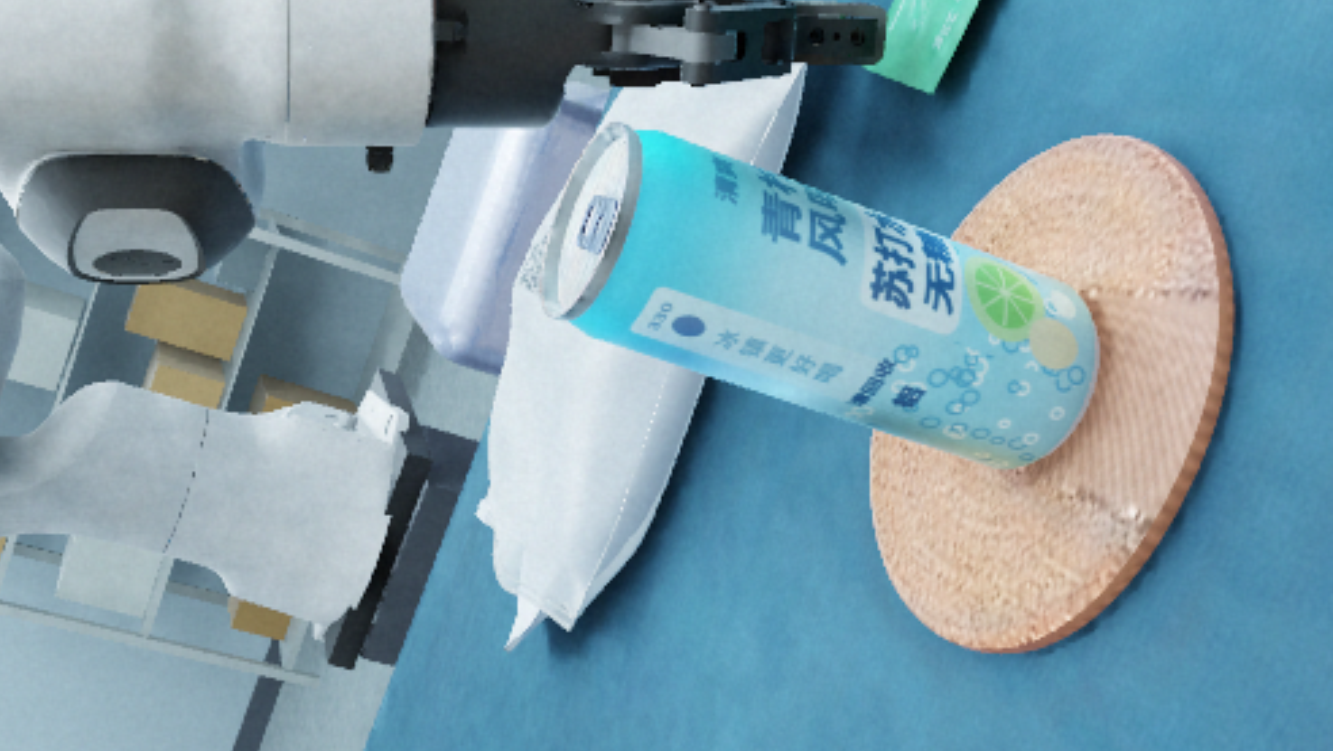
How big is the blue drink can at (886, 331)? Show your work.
Actual size: about 15.1 cm
Endpoints: (558, 208), (1086, 406)
Size in the image = sqrt((1086 - 558)^2 + (406 - 208)^2) = 564 px
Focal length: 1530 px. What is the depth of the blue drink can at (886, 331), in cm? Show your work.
Depth = focal length * actual size / size in the image = 1530 * 15.1 / 564 = 41.0 cm
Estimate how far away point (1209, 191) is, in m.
0.412
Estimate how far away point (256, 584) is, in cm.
111.4
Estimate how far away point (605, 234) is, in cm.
38.1
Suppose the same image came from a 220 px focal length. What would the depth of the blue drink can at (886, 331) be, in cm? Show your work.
Depth = focal length * actual size / size in the image = 220 * 15.1 / 564 = 5.9 cm
